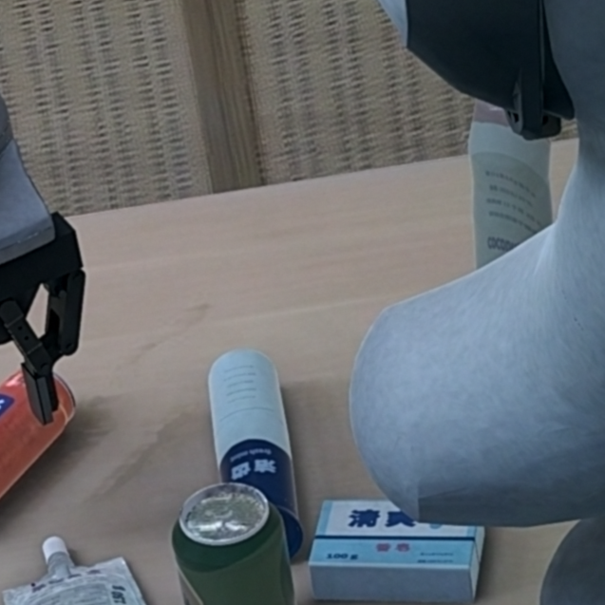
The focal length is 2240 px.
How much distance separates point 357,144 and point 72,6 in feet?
1.20

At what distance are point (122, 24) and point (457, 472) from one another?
5.566 feet

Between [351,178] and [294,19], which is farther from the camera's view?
[294,19]

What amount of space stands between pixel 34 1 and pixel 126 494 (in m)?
1.15

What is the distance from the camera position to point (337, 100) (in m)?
2.58

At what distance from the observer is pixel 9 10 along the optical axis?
253.1 centimetres

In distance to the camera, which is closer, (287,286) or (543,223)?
(543,223)

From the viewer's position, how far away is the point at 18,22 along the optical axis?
8.332 ft

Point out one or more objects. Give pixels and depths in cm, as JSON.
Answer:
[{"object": "green drink can", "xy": [215, 532], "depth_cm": 127.5}]

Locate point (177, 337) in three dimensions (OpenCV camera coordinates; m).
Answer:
(-0.091, 0.026, 1.631)

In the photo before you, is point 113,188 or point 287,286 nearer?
point 287,286

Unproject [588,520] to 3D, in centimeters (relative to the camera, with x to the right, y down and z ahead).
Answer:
(13.2, 10.1, 104.3)

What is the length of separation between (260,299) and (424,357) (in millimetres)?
749

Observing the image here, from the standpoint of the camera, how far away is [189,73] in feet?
8.47

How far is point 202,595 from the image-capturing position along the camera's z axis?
1282mm

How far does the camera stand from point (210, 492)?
1303 mm

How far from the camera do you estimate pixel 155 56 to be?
8.424 feet

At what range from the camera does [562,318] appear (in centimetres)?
79.1
